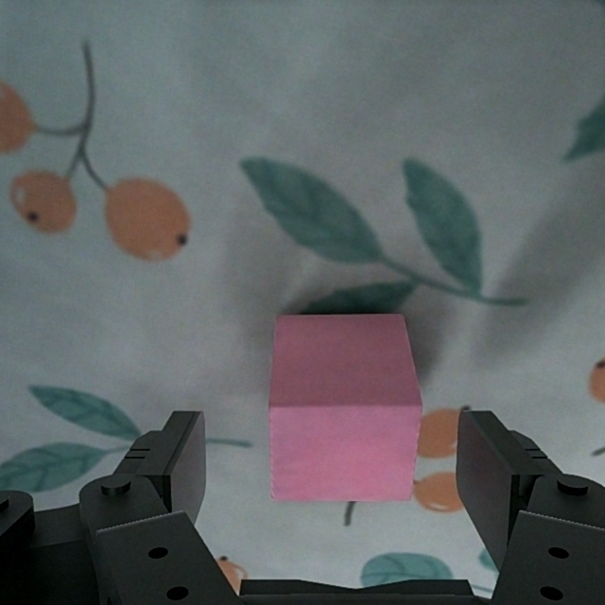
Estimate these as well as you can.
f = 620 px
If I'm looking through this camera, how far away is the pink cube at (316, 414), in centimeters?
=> 14.0 cm
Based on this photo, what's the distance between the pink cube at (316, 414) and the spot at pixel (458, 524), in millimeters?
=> 107 mm
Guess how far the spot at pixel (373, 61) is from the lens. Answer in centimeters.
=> 13.3 cm
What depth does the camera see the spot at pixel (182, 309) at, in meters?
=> 0.169 m
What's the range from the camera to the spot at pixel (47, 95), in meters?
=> 0.137 m
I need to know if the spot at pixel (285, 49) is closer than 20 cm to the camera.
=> yes
